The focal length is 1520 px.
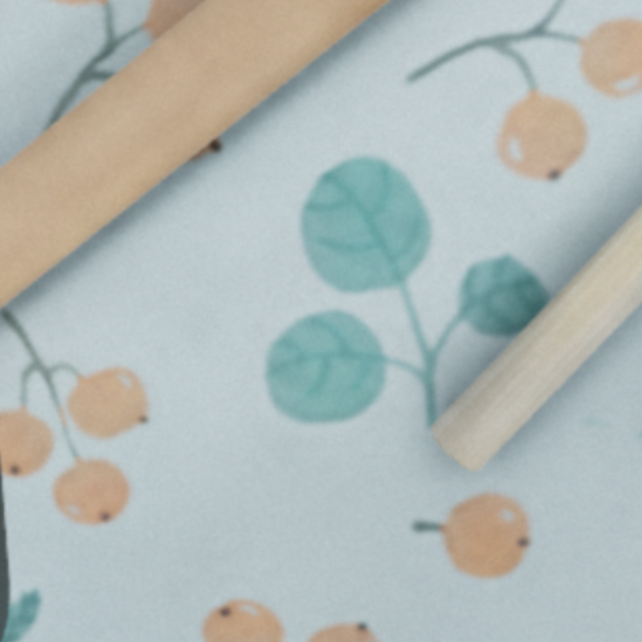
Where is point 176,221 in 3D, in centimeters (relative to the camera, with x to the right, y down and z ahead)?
(-3.8, -2.6, 39.7)

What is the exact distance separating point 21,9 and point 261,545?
15.5 cm

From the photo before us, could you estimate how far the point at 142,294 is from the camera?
0.402 meters

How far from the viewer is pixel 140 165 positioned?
1.209ft

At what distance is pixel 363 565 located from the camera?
41.7 centimetres

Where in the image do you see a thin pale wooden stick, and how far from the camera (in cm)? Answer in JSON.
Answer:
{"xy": [597, 317], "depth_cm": 37.9}

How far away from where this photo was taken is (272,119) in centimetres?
39.0

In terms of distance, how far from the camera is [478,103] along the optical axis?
38.6 cm

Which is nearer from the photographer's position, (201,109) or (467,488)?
(201,109)

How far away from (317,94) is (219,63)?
0.036 metres

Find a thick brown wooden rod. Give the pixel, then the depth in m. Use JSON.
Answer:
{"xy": [224, 73], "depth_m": 0.360}

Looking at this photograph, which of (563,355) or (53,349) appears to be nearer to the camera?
(563,355)

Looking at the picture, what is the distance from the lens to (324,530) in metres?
0.415

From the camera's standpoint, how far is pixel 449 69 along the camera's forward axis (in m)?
0.385

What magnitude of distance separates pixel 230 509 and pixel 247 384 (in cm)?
3.6

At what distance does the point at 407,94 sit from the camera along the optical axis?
38.7cm

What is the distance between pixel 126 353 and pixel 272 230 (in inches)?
2.03

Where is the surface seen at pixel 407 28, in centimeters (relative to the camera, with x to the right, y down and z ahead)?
(2.2, -7.3, 38.3)

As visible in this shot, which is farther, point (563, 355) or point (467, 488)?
point (467, 488)
